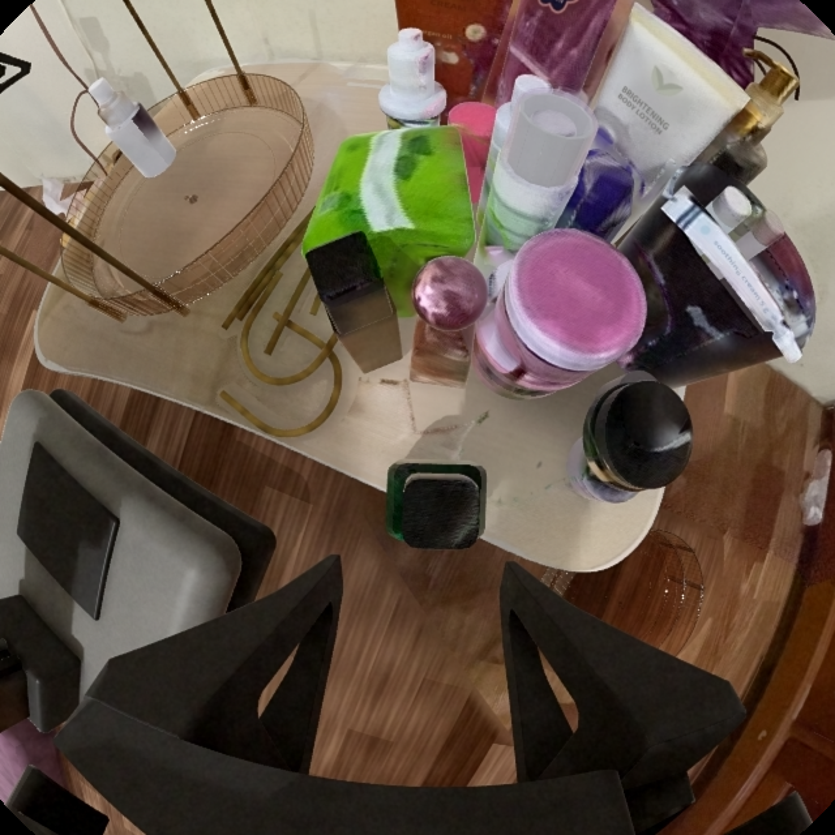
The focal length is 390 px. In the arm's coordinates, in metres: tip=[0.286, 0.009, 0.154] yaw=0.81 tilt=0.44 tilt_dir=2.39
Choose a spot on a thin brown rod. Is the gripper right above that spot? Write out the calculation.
Thin brown rod: at (73, 235)
Spot straight below the gripper: (422, 535)
Gap right in the image ≈ -0.178 m
Gap up in the image ≈ 0.132 m
Image right, in the arm's axes = (cos(yaw), sin(yaw)) = (cos(0.81), sin(0.81)) = (0.689, 0.724)
Image up, in the arm's axes = (-sin(yaw), cos(yaw)) = (-0.724, 0.689)
Move = gap right · image right + gap up · image up = -0.178 · (0.689, 0.724) + 0.132 · (-0.724, 0.689) = (-0.218, -0.038) m
Target = tip + move = (0.286, 0.009) + (-0.218, -0.038) = (0.068, -0.029) m
Length of the move = √((-0.218)² + (-0.038)²) = 0.221 m
Lined up (within 0.02 m)? 0.221 ≥ 0.02, so no
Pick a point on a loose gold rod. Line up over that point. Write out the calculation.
Loose gold rod: at (285, 257)
Spot straight below the gripper: (422, 535)
Gap right in the image ≈ -0.109 m
Gap up in the image ≈ 0.179 m
Image right, in the arm's axes = (cos(yaw), sin(yaw)) = (cos(0.81), sin(0.81)) = (0.689, 0.724)
Image up, in the arm's axes = (-sin(yaw), cos(yaw)) = (-0.724, 0.689)
Move = gap right · image right + gap up · image up = -0.109 · (0.689, 0.724) + 0.179 · (-0.724, 0.689) = (-0.205, 0.044) m
Target = tip + move = (0.286, 0.009) + (-0.205, 0.044) = (0.081, 0.053) m
Length of the move = √((-0.205)² + 0.044²) = 0.210 m
Already lined up (within 0.02 m)? 0.210 ≥ 0.02, so no
